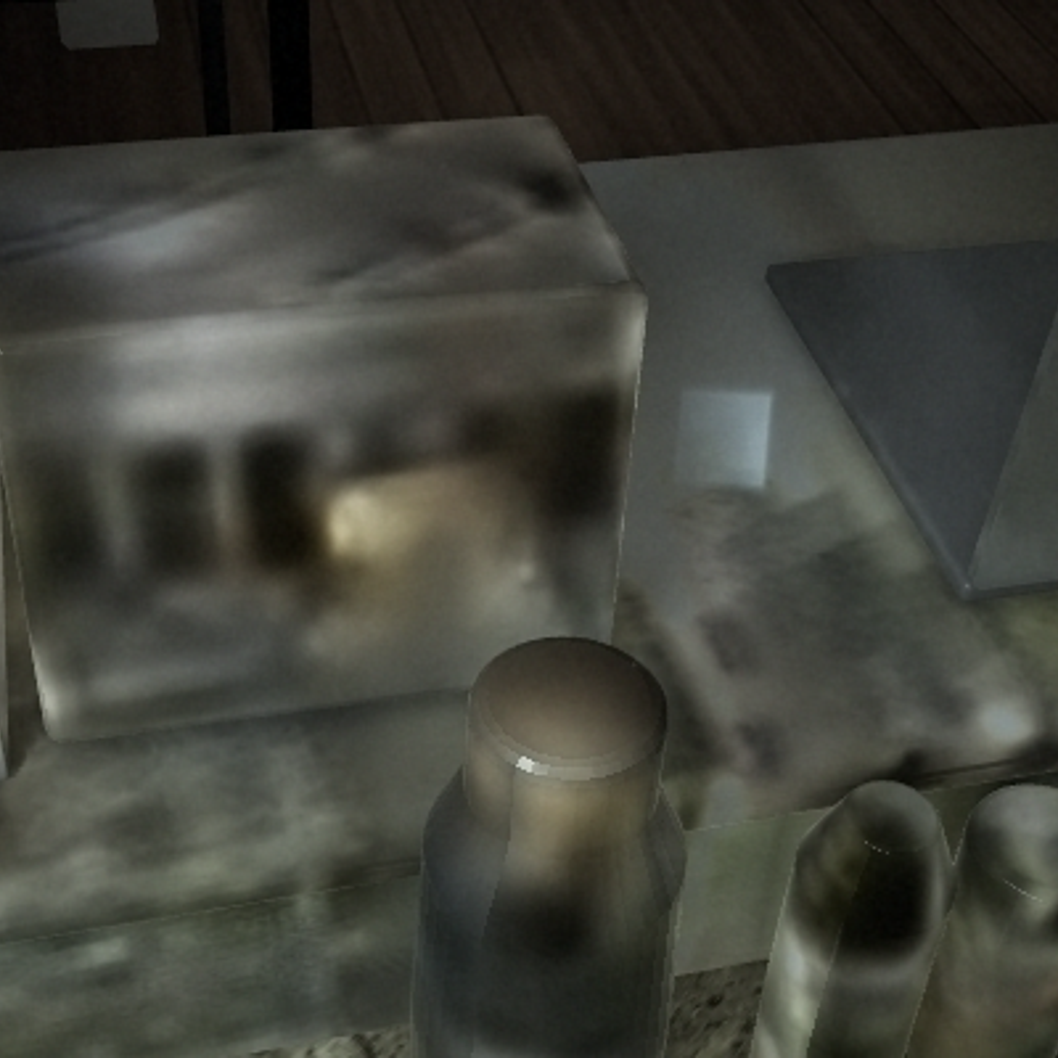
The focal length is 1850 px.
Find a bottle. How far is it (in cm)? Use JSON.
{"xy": [580, 982], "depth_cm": 49.0}
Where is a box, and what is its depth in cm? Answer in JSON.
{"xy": [347, 480], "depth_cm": 55.5}
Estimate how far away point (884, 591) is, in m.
0.68
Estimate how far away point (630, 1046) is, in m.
0.52
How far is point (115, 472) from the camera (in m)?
0.53
